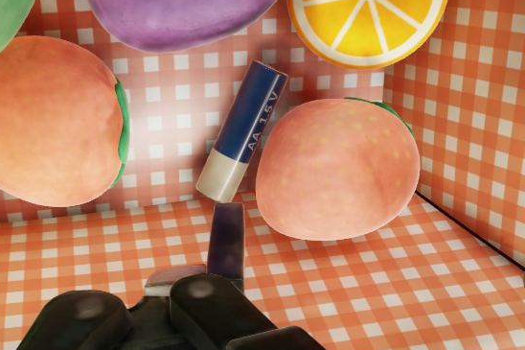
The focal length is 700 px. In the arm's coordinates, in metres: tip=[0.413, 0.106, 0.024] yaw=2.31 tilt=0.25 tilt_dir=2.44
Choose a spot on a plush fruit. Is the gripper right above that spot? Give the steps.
Plush fruit: at (343, 175)
Spot straight below the gripper: (332, 186)
Gap right in the picture ≈ 0.003 m
Gap up in the picture ≈ 0.004 m
Picture right, in the arm's axes = (cos(yaw), sin(yaw)) = (cos(2.31), sin(2.31)) = (-0.674, 0.739)
Picture up, in the arm's axes = (-sin(yaw), cos(yaw)) = (-0.739, -0.674)
Move = gap right × picture right + gap up × picture up = 0.003 × (-0.674, 0.739) + 0.004 × (-0.739, -0.674) = (-0.005, 0.000) m
Goal = tip + move = (0.413, 0.106) + (-0.005, 0.000) = (0.408, 0.106) m
Length of the move = √((-0.005)² + 0.000²) = 0.005 m
Lined up (within 0.02 m)? 0.005 < 0.02, so yes
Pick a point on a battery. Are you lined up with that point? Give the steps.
Battery: at (256, 116)
Spot straight below the gripper: (332, 186)
Gap right in the picture ≈ -0.010 m
Gap up in the picture ≈ 0.009 m
Picture right, in the arm's axes = (cos(yaw), sin(yaw)) = (cos(2.31), sin(2.31)) = (-0.674, 0.739)
Picture up, in the arm's axes = (-sin(yaw), cos(yaw)) = (-0.739, -0.674)
Move = gap right × picture right + gap up × picture up = -0.010 × (-0.674, 0.739) + 0.009 × (-0.739, -0.674) = (0.000, -0.013) m
Goal = tip + move = (0.413, 0.106) + (0.000, -0.013) = (0.413, 0.093) m
Length of the move = √(0.000² + (-0.013)²) = 0.013 m
Lined up (within 0.02 m)? 0.013 < 0.02, so yes
